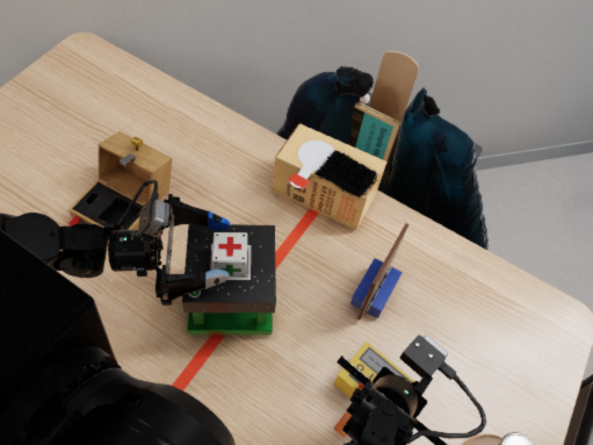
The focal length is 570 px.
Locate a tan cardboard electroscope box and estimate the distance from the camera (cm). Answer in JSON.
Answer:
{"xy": [348, 208], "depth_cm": 97.7}

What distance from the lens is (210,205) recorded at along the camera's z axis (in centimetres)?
102.0

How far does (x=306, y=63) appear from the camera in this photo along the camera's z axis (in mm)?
1492

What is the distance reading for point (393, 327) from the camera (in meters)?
0.920

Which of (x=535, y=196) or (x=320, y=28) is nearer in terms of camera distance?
(x=320, y=28)

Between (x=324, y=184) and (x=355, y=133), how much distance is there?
195 mm

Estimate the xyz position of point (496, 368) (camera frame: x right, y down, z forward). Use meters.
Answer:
(0.316, 0.231, 0.896)

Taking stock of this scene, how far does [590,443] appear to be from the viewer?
32.86 inches

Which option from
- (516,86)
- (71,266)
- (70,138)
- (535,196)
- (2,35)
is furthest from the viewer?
(535,196)

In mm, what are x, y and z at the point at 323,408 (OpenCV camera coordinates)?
(40, 275, 838)

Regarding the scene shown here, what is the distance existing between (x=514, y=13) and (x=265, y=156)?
89.6 centimetres

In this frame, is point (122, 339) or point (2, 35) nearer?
point (122, 339)

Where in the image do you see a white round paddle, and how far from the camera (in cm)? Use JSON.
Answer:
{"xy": [308, 153], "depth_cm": 97.2}

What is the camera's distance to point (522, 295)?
974 millimetres

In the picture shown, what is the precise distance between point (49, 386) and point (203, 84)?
4.001 ft

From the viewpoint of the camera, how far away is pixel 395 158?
1.077m

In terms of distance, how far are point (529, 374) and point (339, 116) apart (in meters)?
0.551

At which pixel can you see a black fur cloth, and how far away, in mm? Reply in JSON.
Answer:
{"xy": [342, 178], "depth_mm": 939}

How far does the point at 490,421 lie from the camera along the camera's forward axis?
85.0cm

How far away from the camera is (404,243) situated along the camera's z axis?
101.1cm

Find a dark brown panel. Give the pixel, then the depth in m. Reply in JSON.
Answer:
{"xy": [399, 239], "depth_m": 0.858}

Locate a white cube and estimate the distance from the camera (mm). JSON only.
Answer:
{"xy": [225, 257], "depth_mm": 778}
